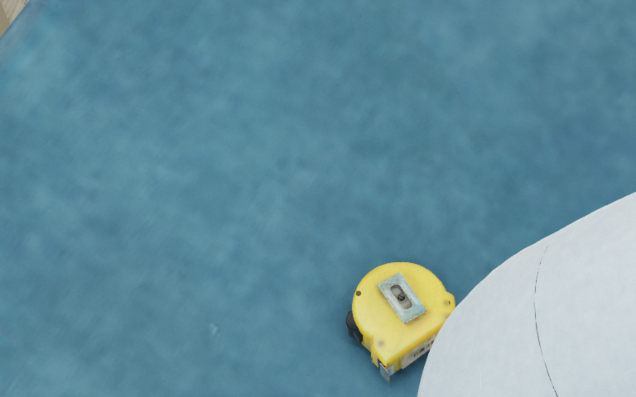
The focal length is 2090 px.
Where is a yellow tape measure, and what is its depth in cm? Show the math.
Position in the image: (380, 312)
Edge pixels: (361, 342), (437, 278)
Size in the image = √((437 − 361)² + (342 − 278)²) = 99 px
Real size ≈ 6.4 cm
Distance from the camera = focal length × real size / size in the image = 2090 × 6.4 / 99 = 135.1 cm
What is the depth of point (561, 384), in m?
0.697
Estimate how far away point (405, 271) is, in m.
1.354
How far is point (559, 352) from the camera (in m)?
0.698
